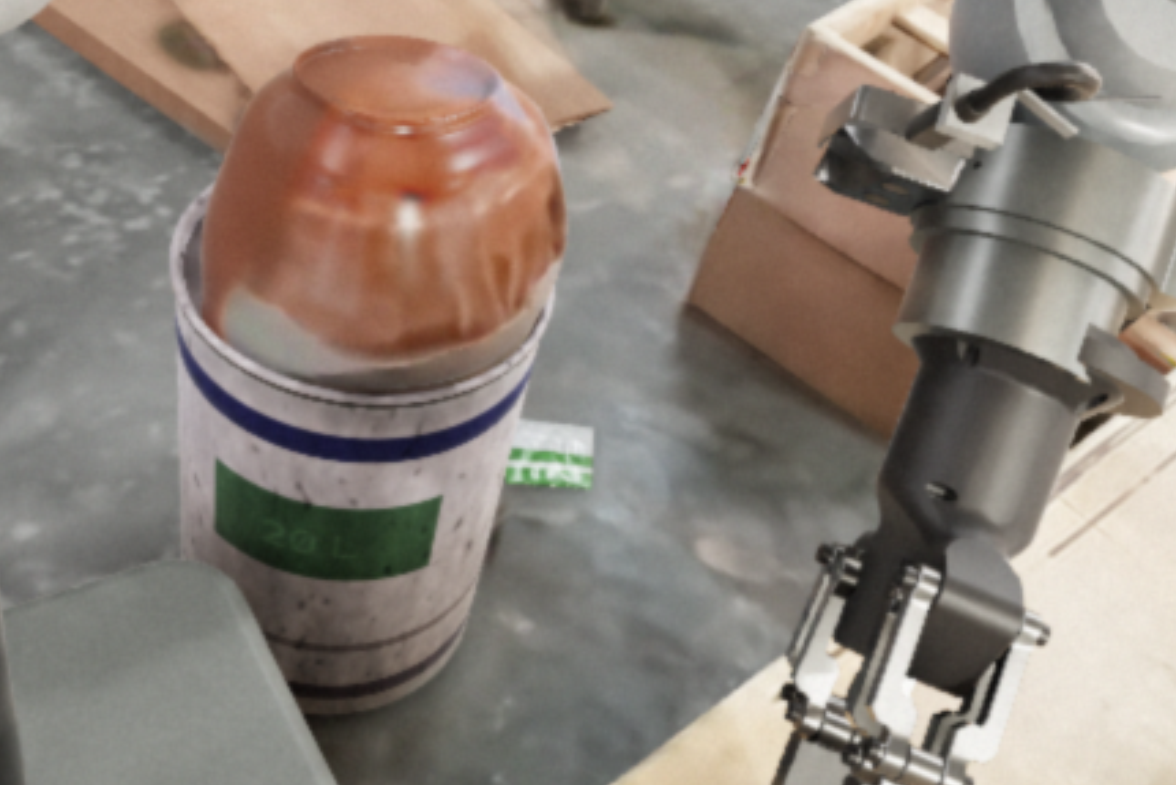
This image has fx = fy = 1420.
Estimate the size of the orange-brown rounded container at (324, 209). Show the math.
Actual size: about 29.6 cm
Edge pixels: (331, 390), (447, 43)
Size in the image = sqrt((447 - 331)^2 + (390 - 43)^2) = 366 px
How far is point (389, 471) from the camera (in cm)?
113.0
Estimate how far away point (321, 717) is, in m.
1.376
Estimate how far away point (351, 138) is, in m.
0.995
